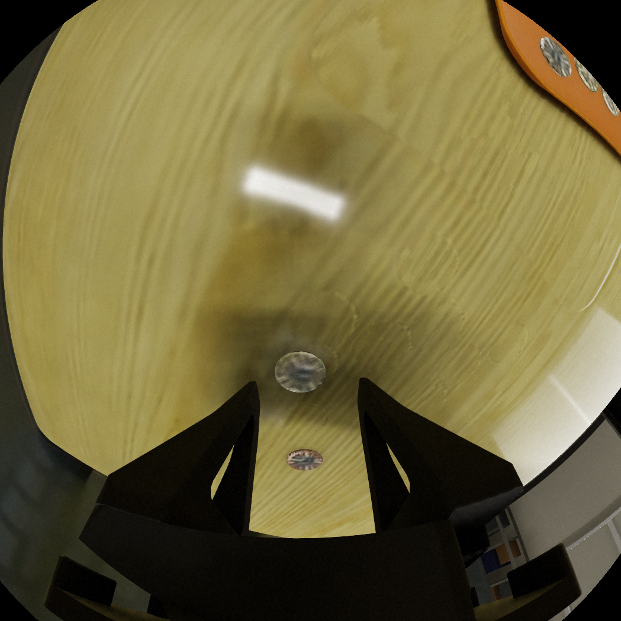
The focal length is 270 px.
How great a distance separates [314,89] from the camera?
3.07 inches

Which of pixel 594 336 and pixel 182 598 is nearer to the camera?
pixel 182 598

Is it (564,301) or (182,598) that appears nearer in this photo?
(182,598)

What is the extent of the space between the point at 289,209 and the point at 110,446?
241 mm

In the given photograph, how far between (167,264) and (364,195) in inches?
3.44

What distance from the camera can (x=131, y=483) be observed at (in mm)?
37

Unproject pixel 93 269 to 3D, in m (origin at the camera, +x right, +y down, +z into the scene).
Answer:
(-0.109, -0.023, 0.104)

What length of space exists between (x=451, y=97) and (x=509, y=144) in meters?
0.03

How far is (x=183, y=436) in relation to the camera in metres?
0.06

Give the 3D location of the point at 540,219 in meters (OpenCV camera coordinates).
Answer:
(0.117, -0.049, 0.096)

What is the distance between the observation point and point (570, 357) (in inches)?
5.29

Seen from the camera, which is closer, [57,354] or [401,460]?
[401,460]

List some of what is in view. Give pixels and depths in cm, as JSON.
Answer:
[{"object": "coin", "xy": [304, 462], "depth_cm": 16.2}]

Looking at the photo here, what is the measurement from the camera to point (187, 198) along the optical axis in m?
0.10

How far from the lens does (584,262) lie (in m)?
0.10

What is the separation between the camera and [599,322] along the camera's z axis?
0.12m

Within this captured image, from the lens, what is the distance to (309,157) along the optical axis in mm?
90

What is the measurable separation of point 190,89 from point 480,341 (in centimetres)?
18.2
